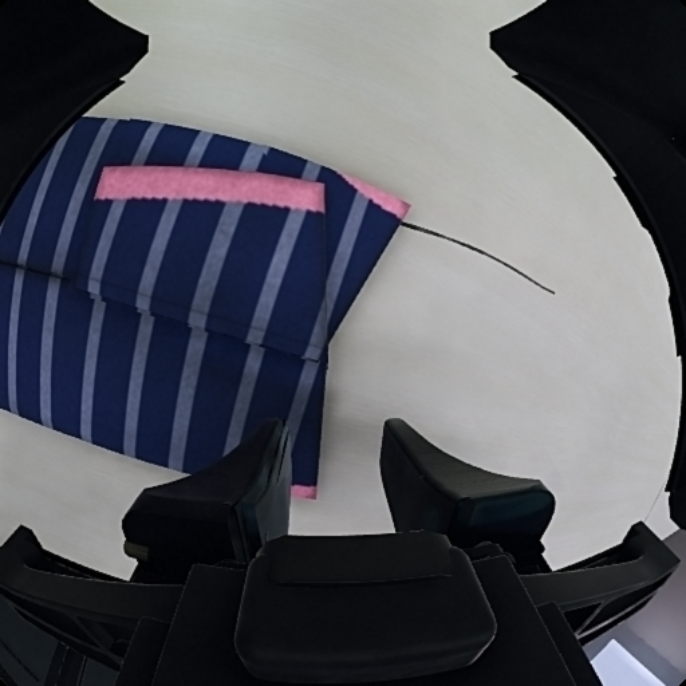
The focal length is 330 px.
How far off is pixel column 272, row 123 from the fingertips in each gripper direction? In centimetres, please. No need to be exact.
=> Left by 3 cm / up by 14 cm / forward by 5 cm
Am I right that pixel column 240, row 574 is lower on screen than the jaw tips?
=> Yes
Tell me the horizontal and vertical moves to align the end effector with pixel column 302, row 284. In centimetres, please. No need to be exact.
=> Left by 1 cm / up by 6 cm
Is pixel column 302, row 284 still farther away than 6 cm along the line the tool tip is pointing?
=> No
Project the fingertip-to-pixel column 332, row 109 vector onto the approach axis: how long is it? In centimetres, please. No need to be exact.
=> 6 cm
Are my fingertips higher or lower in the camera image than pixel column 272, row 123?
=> Lower
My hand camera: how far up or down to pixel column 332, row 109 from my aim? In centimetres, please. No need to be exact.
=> Up by 15 cm
